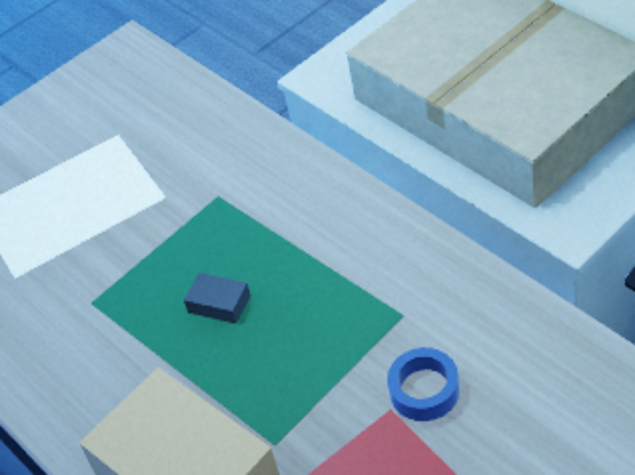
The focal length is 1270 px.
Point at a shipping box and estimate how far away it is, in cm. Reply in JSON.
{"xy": [472, 76], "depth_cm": 253.2}
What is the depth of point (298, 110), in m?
2.81
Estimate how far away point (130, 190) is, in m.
2.36
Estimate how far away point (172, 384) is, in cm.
192.5
